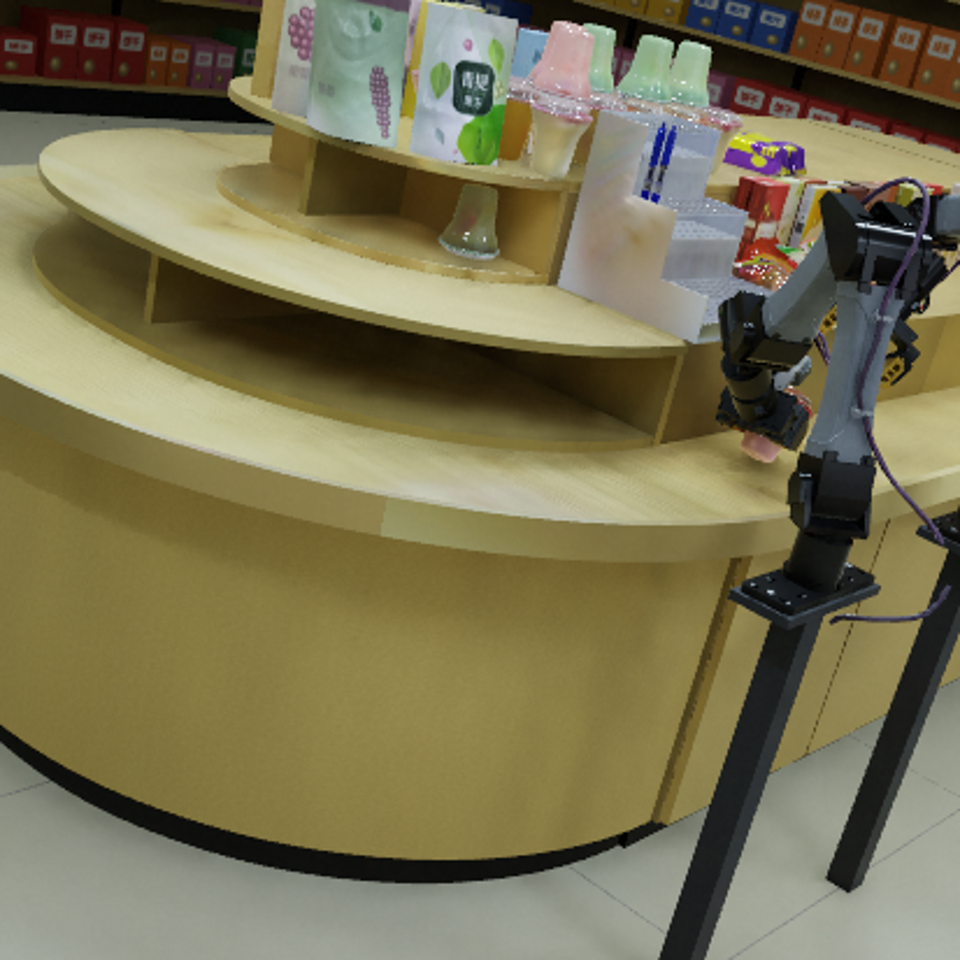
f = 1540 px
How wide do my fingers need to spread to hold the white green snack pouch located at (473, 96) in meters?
Around 0.12 meters across.

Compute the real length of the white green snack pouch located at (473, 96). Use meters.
I'd guess 0.19 meters.

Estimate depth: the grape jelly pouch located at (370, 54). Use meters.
Looks like 2.00 meters.

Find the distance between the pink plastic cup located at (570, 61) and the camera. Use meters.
The depth is 2.10 meters.

